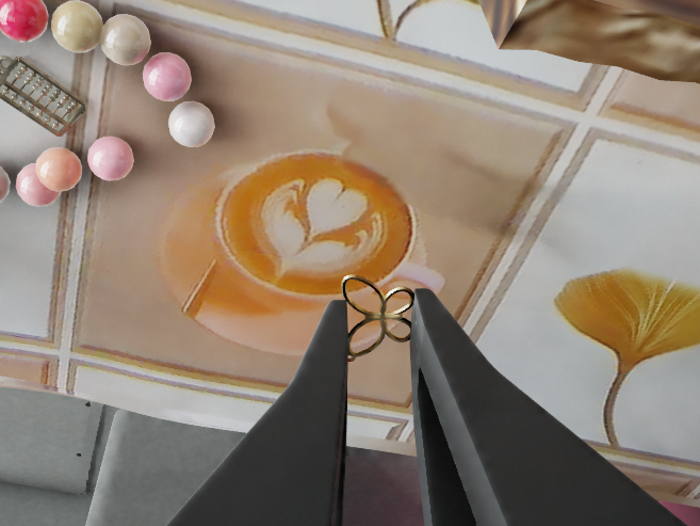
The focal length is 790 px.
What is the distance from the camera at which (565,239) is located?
19.1 cm

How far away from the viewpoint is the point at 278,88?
16.2 centimetres

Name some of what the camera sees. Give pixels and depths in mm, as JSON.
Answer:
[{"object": "gold open butterfly charm", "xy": [367, 314], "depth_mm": 148}, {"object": "multicolour bead bracelet", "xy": [70, 30], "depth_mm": 142}]

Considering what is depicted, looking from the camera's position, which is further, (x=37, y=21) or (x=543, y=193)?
(x=543, y=193)

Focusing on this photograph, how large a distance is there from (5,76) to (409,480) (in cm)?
58.0

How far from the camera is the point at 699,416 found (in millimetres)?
234

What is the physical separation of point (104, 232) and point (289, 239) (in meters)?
0.043

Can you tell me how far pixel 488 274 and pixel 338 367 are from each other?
87 millimetres

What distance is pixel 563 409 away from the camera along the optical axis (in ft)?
0.760

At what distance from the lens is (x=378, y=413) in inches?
9.08

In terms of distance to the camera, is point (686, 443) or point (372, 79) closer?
point (372, 79)

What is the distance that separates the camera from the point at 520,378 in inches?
8.77

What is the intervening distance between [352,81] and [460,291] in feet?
0.212

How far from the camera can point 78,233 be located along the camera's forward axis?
0.183 m

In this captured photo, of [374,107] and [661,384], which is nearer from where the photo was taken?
[374,107]

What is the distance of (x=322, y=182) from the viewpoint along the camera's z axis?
17.8cm

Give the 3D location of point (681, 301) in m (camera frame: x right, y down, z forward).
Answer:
(0.084, 0.010, 0.204)

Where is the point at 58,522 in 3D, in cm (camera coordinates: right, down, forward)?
(-24.2, 21.5, 65.6)
